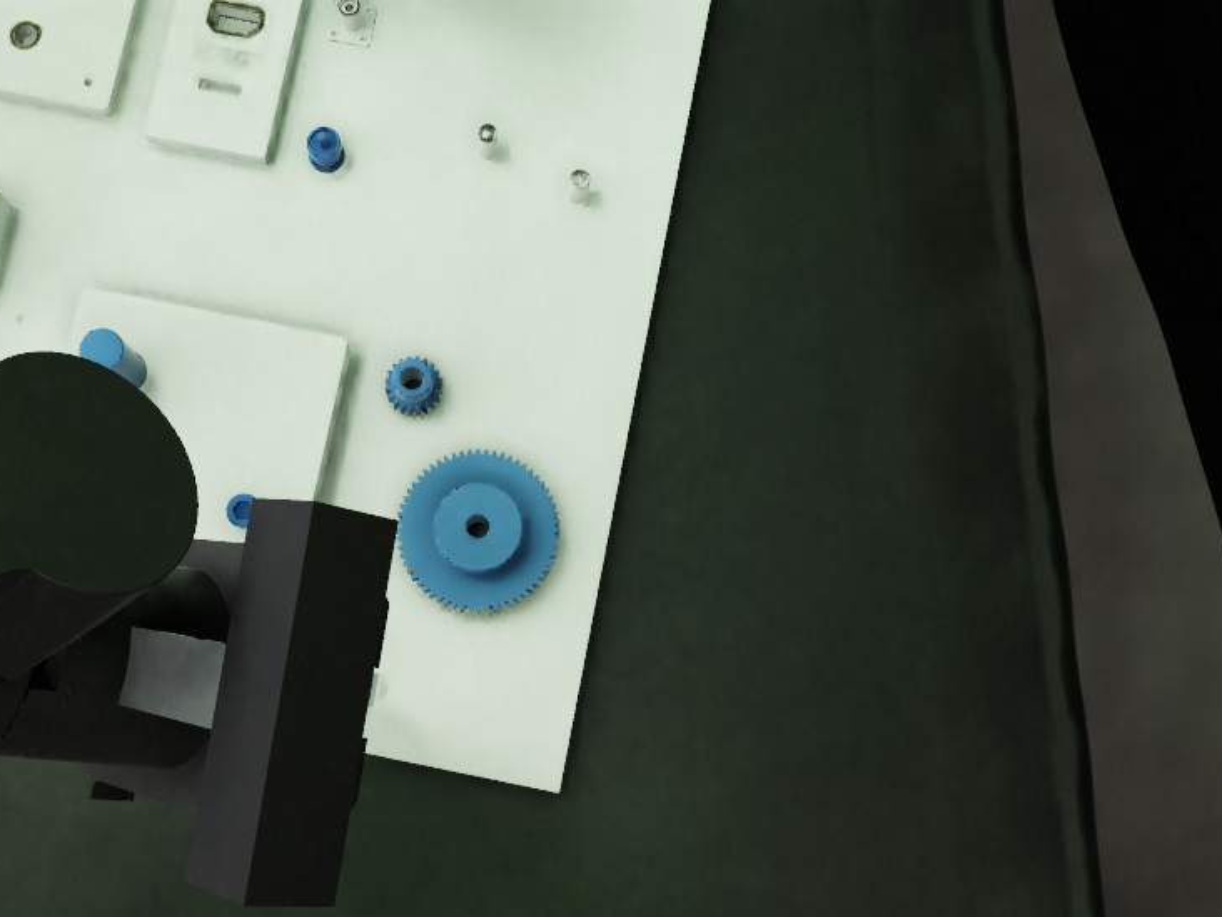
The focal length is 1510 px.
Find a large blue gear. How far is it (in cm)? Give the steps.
Position in the image: (508, 543)
Edge pixels: (402, 561), (550, 502)
Apparent size = sqrt((550 - 402)**2 + (561 - 502)**2) = 159 px
True size ~ 6.0 cm
Distance from the camera = focal length * true size / apparent size = 1510 * 6.0 / 159 = 57.0 cm
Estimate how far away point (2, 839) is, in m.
0.568
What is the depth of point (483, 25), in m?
0.610
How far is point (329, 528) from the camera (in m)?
0.342
